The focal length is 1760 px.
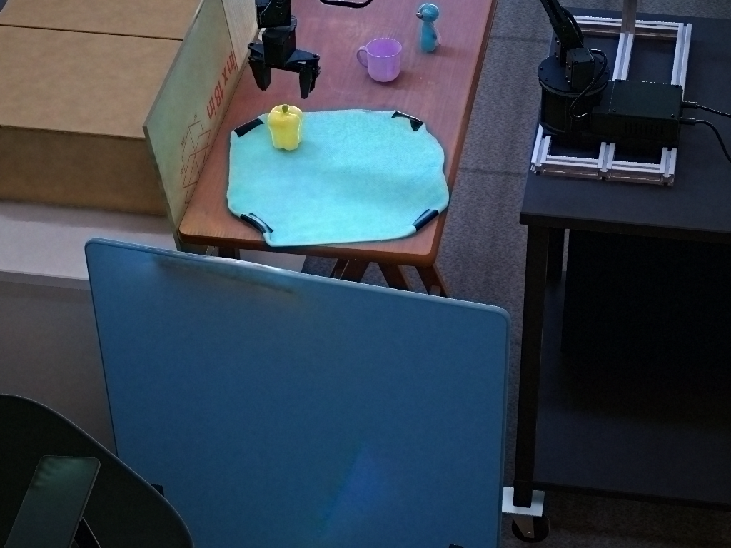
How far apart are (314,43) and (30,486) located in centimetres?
88.6

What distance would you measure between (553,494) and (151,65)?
96.0cm

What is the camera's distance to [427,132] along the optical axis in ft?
8.04

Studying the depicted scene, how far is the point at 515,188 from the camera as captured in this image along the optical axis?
3500 millimetres

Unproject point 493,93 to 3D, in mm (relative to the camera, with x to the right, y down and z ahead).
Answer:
(274, -385, 3756)

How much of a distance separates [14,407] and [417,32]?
82.1 centimetres

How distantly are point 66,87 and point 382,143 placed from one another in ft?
1.54

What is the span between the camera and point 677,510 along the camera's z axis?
2.84 m

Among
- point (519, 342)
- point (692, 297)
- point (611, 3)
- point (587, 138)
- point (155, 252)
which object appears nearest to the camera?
point (155, 252)

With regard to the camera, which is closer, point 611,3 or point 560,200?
point 560,200

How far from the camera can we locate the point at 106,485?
2304 mm

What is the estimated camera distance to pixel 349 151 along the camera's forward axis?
2.42 metres

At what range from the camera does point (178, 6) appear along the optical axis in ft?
8.80

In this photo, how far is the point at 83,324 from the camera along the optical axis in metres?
2.48

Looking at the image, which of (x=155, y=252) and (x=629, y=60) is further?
(x=629, y=60)

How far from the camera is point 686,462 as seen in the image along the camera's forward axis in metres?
2.72

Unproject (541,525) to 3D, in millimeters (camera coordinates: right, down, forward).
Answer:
(276, 395, 2757)
